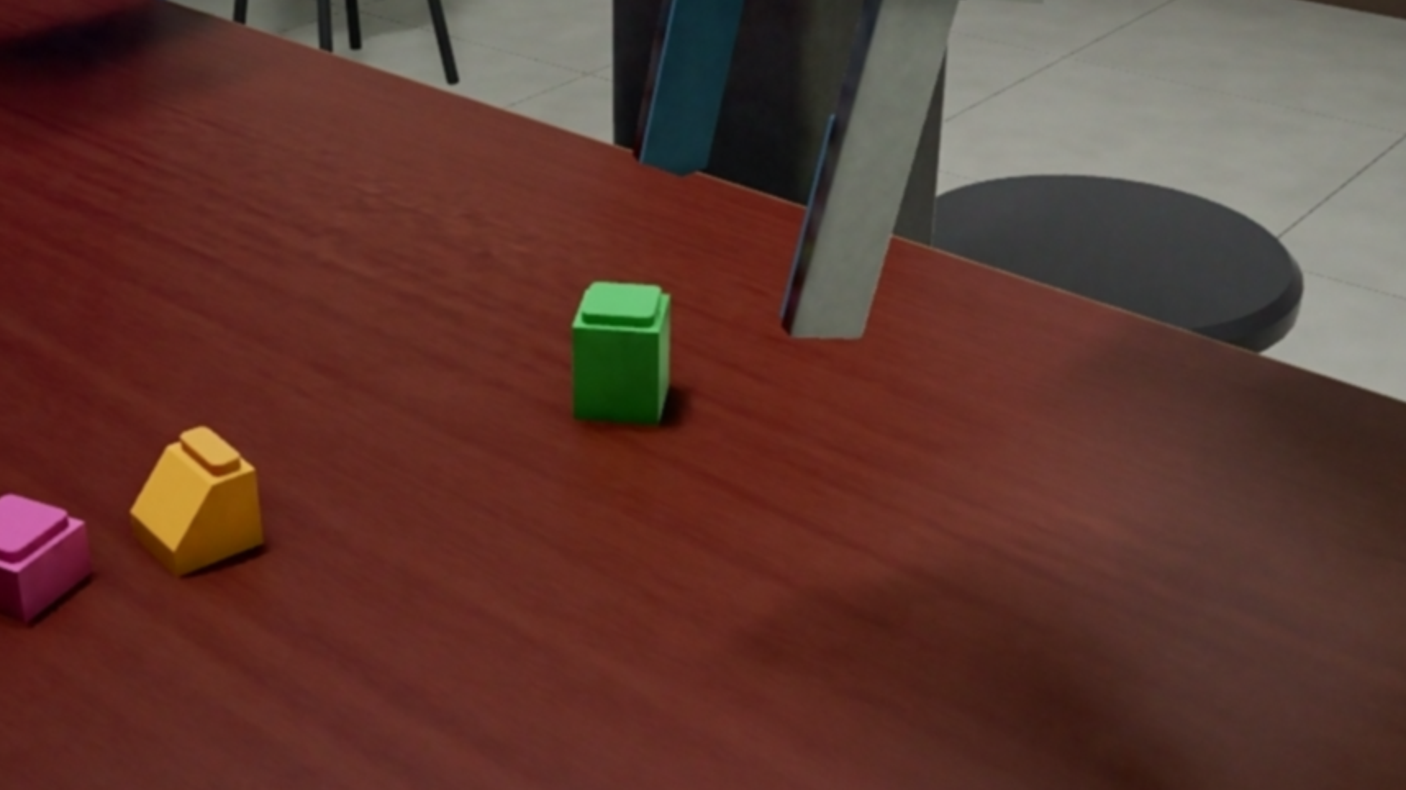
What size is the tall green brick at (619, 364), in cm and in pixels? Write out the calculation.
True size ≈ 5.1 cm
Edges: (618, 422), (622, 283)
Size in the image = sqrt((622 - 618)^2 + (422 - 283)^2) = 139 px
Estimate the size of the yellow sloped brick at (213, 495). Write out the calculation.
True size ≈ 4.3 cm
Edges: (155, 556), (245, 462)
Size in the image = sqrt((245 - 155)^2 + (556 - 462)^2) = 130 px
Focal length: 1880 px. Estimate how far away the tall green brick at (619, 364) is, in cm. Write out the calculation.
Distance = focal length * true size / size in the image = 1880 * 5.1 / 139 = 69.0 cm
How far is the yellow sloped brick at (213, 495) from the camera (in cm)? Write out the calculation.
Distance = focal length * true size / size in the image = 1880 * 4.3 / 130 = 62.2 cm
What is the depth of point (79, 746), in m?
0.533
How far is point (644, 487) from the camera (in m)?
0.653
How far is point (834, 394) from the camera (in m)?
0.711
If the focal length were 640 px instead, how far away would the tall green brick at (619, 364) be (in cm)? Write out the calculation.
Distance = focal length * true size / size in the image = 640 * 5.1 / 139 = 23.5 cm
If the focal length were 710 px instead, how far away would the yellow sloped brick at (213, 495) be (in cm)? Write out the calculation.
Distance = focal length * true size / size in the image = 710 * 4.3 / 130 = 23.5 cm
